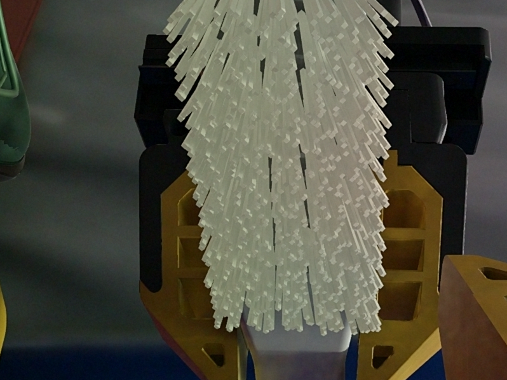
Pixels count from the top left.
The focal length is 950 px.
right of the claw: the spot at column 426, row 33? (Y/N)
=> Y
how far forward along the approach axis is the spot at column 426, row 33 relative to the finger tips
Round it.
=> about 12 cm
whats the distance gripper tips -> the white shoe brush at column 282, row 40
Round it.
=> about 4 cm
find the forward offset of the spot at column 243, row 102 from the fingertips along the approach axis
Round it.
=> about 2 cm
